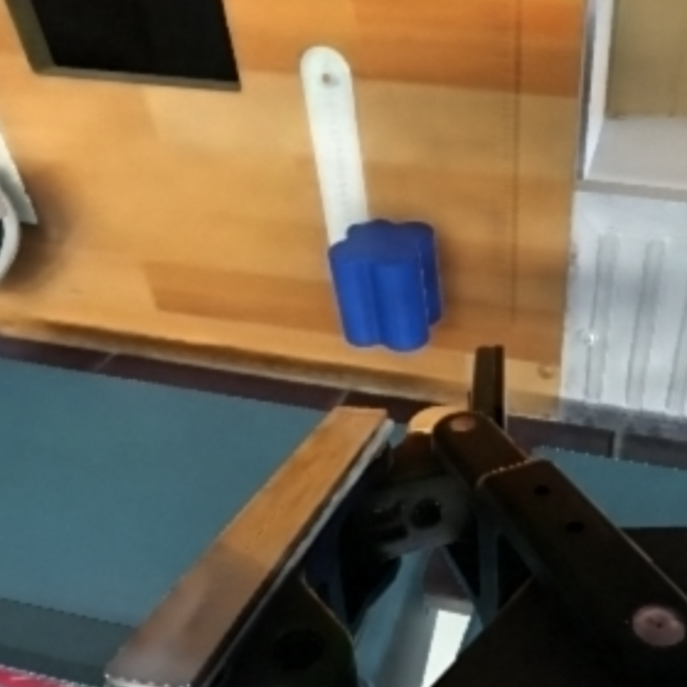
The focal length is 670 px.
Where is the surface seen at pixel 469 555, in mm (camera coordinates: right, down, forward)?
(24, 38, 122)

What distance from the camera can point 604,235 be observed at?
0.24 m

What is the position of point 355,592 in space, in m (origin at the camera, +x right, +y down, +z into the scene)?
(0.004, 0.042, 0.119)

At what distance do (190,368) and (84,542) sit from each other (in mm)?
142

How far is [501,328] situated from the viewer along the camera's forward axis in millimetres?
285

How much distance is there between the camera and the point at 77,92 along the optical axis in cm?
30.2

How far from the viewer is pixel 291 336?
1.113 ft

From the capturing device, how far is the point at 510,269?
0.27m

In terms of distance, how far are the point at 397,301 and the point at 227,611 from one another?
0.18 meters

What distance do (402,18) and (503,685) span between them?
212 millimetres

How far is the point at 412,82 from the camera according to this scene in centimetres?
23.7

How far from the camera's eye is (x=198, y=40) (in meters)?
0.59

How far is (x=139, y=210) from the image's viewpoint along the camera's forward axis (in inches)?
12.94

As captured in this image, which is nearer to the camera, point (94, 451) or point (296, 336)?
point (94, 451)

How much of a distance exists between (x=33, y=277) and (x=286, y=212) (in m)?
0.15

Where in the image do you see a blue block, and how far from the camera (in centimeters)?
(392,281), 24.8 centimeters
